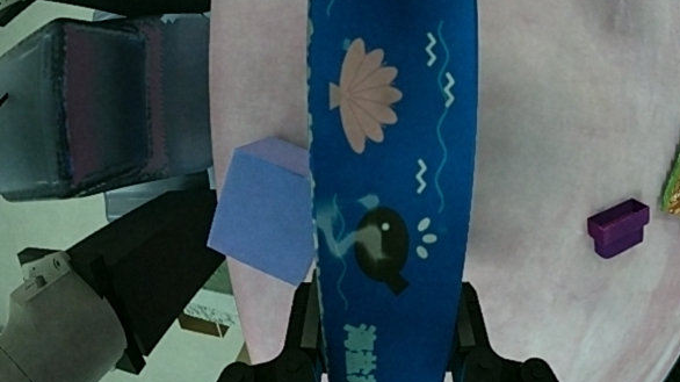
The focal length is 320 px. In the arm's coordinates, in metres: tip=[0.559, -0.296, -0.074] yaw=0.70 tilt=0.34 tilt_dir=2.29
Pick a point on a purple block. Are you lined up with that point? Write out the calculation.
Purple block: at (617, 224)
Where the gripper would land: (383, 266)
Error right in the image ≈ 0.216 m
Error up in the image ≈ -0.008 m (as if seen from straight overhead; perspective puts the point's pixel above the landing spot)
Image right, in the arm's axes = (cos(yaw), sin(yaw)) = (cos(0.70), sin(0.70)) = (0.765, 0.644)
Image up, in the arm's axes = (-sin(yaw), cos(yaw)) = (-0.644, 0.765)
Move = error right × image right + error up × image up = 0.216 × (0.765, 0.644) + (-0.008) × (-0.644, 0.765) = (0.170, 0.133) m
New position = tip + move = (0.559, -0.296) + (0.170, 0.133) = (0.729, -0.163) m
Length of the move = √(0.170² + 0.133²) = 0.216 m
Lined up (within 0.02 m)? 0.216 ≥ 0.02, so no
